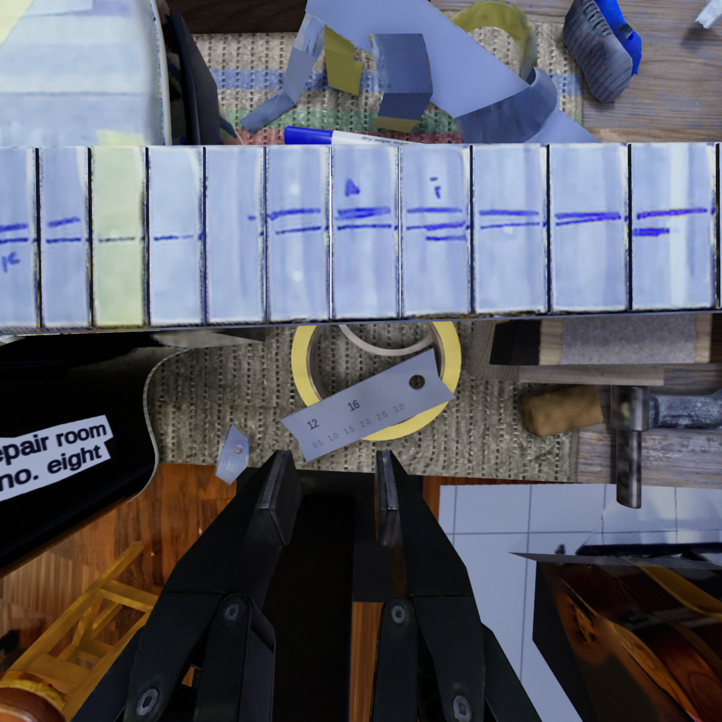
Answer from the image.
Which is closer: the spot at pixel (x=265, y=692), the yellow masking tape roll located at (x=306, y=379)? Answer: the spot at pixel (x=265, y=692)
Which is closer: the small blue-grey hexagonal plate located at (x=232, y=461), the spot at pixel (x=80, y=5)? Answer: the spot at pixel (x=80, y=5)
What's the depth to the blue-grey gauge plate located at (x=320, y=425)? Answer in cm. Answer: 16.0 centimetres
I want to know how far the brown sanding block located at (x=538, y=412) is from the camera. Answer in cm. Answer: 16.6 centimetres
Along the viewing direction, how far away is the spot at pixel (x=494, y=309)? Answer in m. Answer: 0.078 metres
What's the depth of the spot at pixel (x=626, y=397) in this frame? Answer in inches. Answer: 6.6 inches
